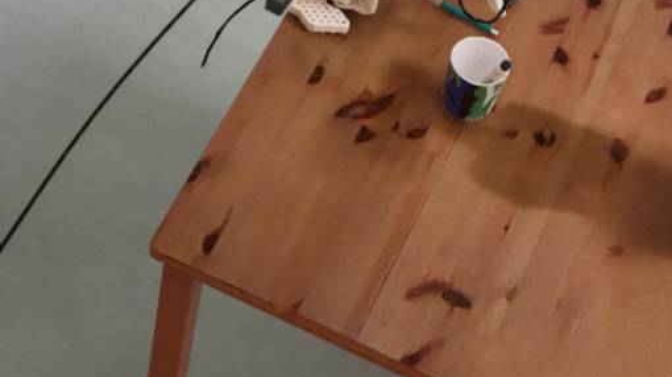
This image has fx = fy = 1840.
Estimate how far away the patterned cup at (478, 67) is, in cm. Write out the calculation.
True size ~ 11.5 cm
Opposite edges: (465, 119), (486, 38)
Size in the image = sqrt((486 - 465)**2 + (119 - 38)**2) = 84 px
Distance from the camera = focal length * true size / size in the image = 1840 * 11.5 / 84 = 251.9 cm
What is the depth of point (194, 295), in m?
2.452
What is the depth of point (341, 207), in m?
2.400
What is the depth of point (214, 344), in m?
3.056
